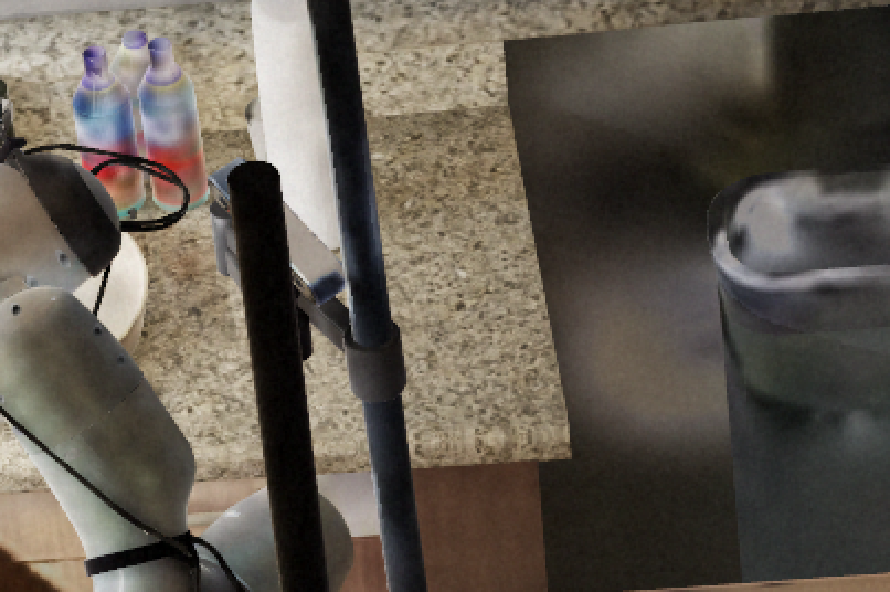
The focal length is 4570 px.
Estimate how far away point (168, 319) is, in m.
4.411
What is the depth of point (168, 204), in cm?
452.6
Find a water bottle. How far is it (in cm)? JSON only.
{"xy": [107, 120], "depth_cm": 445.6}
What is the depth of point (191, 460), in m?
3.559
